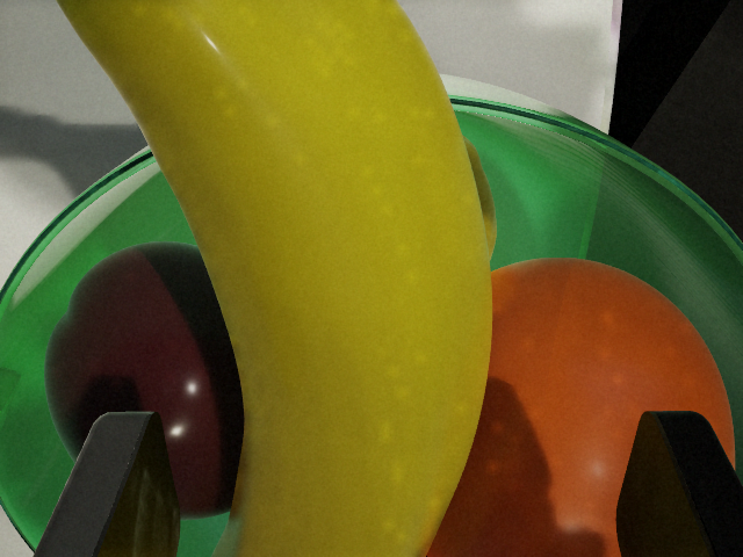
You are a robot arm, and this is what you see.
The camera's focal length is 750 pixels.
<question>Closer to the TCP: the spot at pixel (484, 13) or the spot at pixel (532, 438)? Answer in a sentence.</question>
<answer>The closer one is the spot at pixel (532, 438).</answer>
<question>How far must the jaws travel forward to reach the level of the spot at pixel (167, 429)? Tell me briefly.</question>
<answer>1.0 inches.</answer>
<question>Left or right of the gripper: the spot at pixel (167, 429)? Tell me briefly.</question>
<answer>Left for the spot at pixel (167, 429).</answer>
